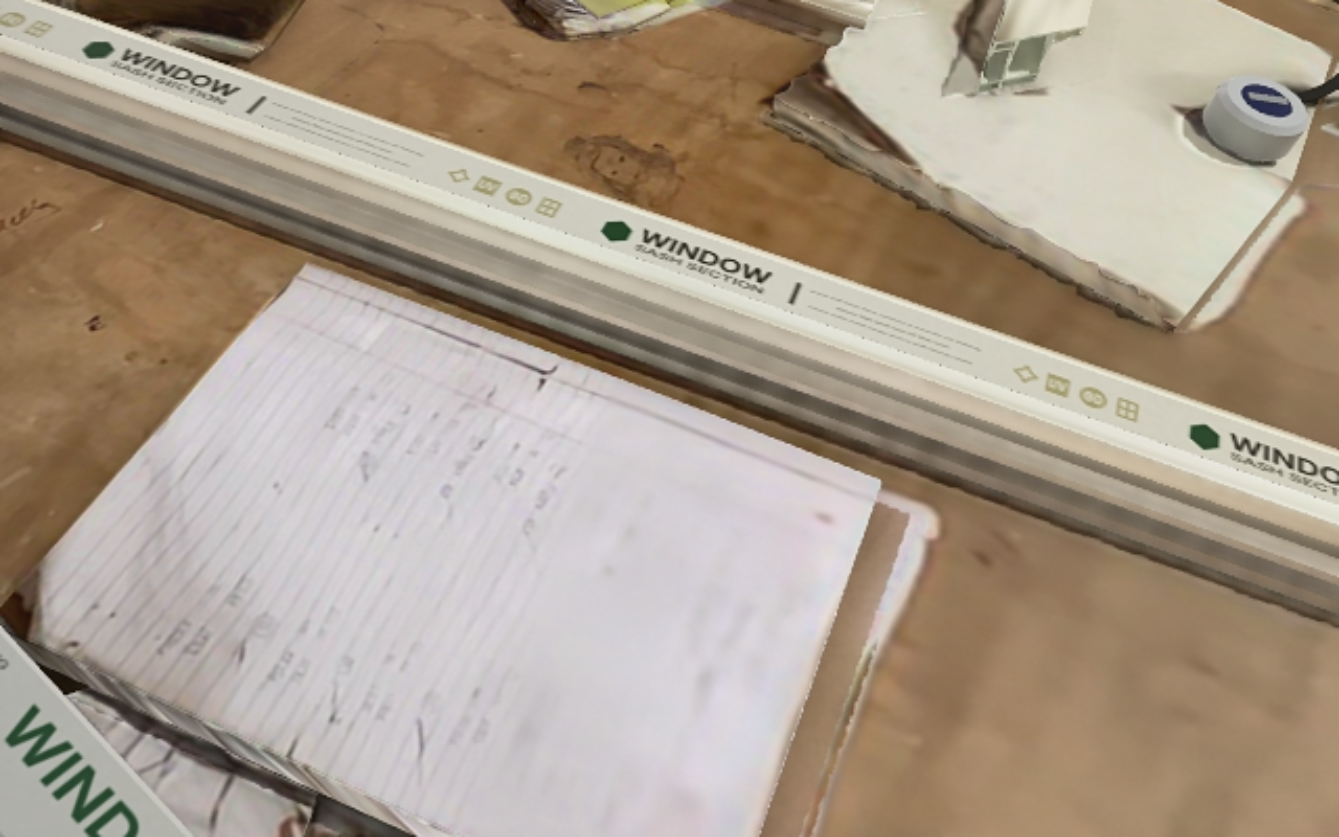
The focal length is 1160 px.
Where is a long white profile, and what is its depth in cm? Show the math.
Location: (846, 340)
Endpoints: (649, 363), (698, 228)
Size in the image = √((698 − 649)² + (363 − 228)²) = 144 px
Actual size ≈ 7.4 cm
Depth = focal length × actual size / size in the image = 1160 × 7.4 / 144 = 59.6 cm
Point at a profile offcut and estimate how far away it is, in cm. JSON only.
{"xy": [1015, 38], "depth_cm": 73.0}
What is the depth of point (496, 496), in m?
0.51
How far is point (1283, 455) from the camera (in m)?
0.55
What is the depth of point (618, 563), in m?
0.50
